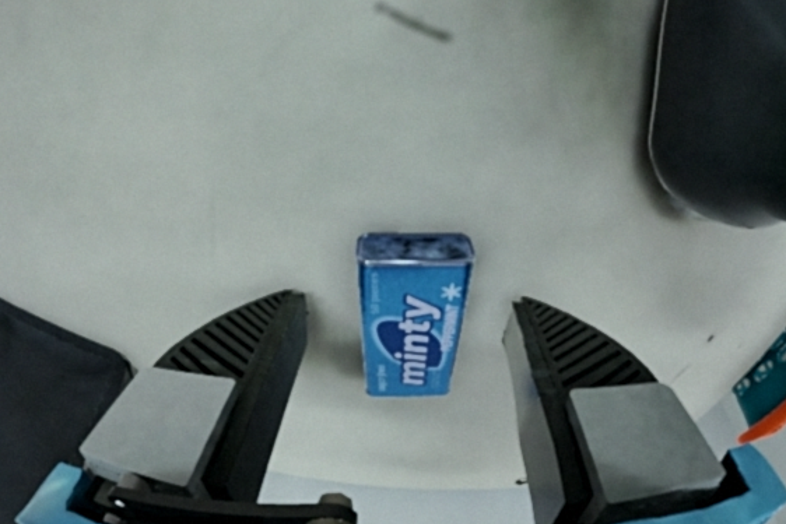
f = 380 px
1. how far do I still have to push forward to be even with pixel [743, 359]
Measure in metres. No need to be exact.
0.04 m
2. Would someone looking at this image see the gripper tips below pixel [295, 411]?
no
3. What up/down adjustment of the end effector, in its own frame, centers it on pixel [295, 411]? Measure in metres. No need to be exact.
0.09 m down
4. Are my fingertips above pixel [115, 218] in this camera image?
no
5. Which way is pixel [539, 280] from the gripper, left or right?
right
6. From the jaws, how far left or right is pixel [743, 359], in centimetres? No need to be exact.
29 cm to the right
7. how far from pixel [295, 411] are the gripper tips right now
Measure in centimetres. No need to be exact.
11 cm
